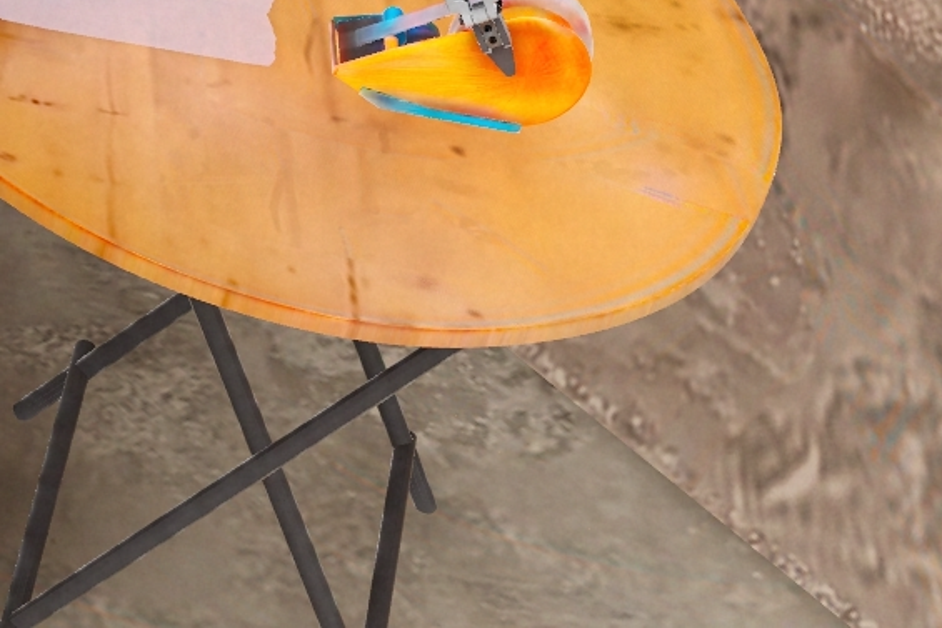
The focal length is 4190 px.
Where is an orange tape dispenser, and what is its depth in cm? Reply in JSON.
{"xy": [384, 45], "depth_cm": 283.0}
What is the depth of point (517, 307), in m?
2.765
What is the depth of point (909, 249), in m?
3.340
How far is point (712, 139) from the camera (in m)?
2.981
